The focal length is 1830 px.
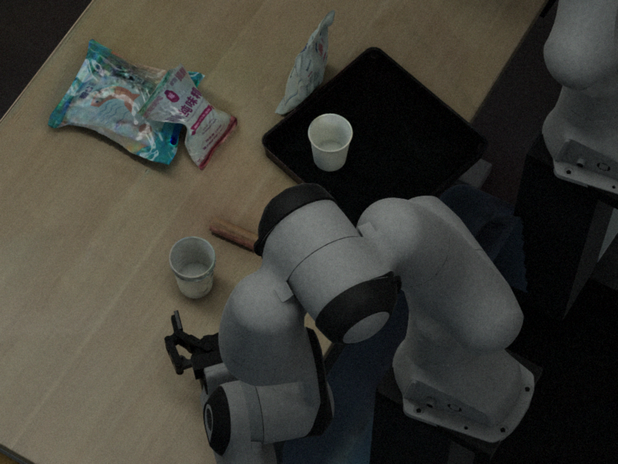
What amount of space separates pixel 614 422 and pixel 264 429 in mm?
1188

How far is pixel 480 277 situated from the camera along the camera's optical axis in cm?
248.3

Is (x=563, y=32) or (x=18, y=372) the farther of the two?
(x=18, y=372)

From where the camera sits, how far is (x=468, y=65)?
124.60 inches

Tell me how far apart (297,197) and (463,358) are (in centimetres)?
54.5

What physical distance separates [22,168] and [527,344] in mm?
1132

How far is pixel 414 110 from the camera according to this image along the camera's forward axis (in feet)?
10.221

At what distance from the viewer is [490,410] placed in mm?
2781

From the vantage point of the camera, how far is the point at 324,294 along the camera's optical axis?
7.384ft

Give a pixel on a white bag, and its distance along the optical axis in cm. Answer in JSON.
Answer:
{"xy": [314, 54], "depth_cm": 300.4}

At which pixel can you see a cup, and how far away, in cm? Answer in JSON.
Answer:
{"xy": [194, 250], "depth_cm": 293.4}

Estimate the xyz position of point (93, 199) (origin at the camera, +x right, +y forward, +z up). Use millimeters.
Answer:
(-359, 3041, 55)

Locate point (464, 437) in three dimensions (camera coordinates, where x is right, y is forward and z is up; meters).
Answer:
(0.240, 2.820, -0.316)

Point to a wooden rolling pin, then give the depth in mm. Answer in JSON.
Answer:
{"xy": [224, 225], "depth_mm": 2988}

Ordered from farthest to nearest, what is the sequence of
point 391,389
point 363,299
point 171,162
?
point 171,162
point 391,389
point 363,299

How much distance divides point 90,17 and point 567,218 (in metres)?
0.905

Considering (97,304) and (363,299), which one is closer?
(363,299)

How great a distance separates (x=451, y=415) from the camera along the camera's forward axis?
2832mm

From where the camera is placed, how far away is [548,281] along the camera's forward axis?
3409 millimetres

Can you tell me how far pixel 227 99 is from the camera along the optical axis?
3.132 meters
